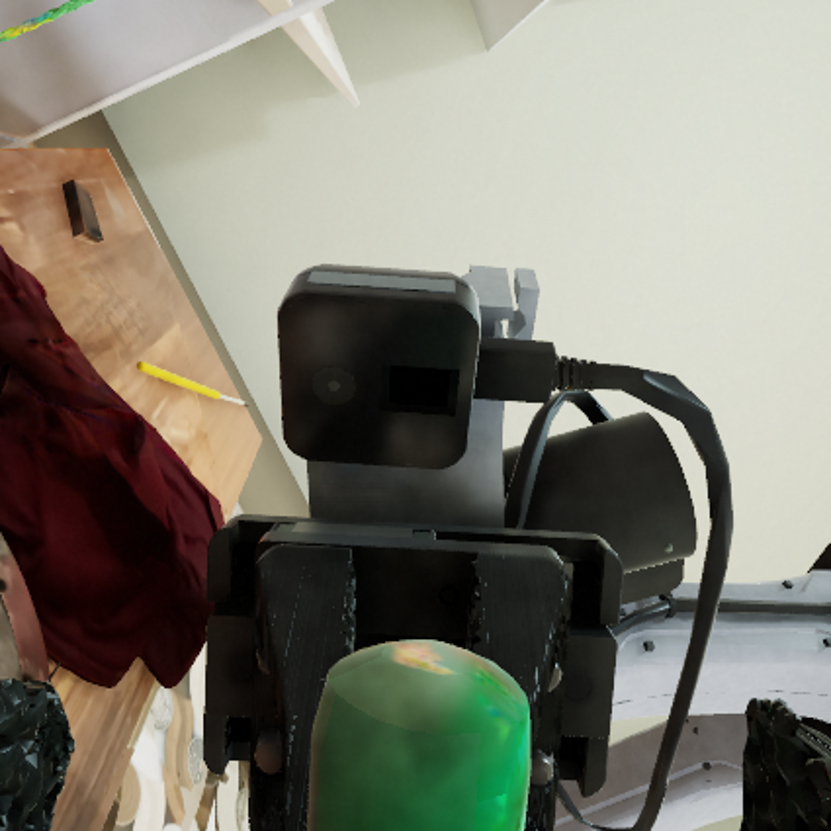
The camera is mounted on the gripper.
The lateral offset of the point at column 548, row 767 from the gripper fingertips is 0.030 m right.
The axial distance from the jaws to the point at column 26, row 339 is 0.341 m.
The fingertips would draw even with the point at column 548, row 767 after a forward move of 0.043 m.
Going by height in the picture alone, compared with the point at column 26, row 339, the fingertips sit lower.
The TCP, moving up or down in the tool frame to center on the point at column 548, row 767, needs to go 0.051 m down.
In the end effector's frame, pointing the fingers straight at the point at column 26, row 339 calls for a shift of 0.242 m left and 0.032 m down.
